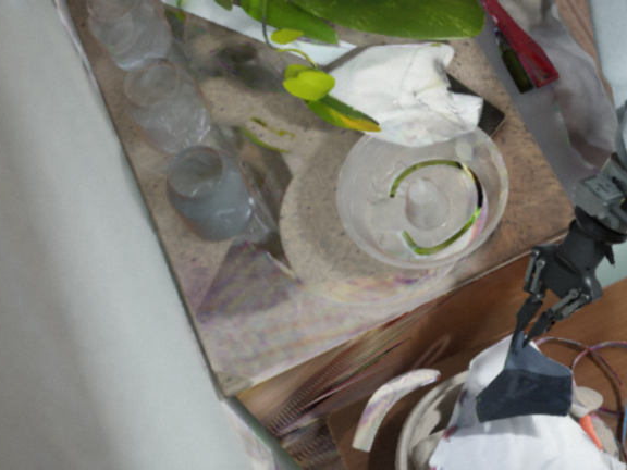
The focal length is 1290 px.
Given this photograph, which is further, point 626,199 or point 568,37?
point 568,37

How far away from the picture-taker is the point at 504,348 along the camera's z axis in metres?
1.700

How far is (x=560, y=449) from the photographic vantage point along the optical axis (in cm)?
163.0

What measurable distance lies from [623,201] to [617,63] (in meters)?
0.147

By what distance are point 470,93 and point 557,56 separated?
0.831 feet

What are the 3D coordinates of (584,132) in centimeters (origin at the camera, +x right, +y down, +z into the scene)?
(39.6, -15.1, 187.6)

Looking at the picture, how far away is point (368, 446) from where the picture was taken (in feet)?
5.457

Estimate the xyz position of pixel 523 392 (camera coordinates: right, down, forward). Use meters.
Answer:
(0.253, 0.190, 1.549)

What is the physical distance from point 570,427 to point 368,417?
25.9 cm

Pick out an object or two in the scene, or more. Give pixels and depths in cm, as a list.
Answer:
- red elongated slab [526, 51]: 191.1 cm
- potted plant [414, 13]: 171.7 cm
- clear round container [367, 178]: 170.6 cm
- dark folded fabric [523, 374]: 152.5 cm
- glass jar [201, 186]: 178.0 cm

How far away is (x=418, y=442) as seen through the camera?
170.6 centimetres

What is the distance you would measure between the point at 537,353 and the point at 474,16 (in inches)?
18.26

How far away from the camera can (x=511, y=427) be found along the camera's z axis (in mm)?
1654

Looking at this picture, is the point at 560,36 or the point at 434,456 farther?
the point at 560,36

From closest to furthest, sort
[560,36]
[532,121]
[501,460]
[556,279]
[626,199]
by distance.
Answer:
[626,199], [556,279], [501,460], [532,121], [560,36]

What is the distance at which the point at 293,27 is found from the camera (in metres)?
1.772

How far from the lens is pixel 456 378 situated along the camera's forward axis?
66.79 inches

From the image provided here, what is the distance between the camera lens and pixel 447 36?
1.693 metres
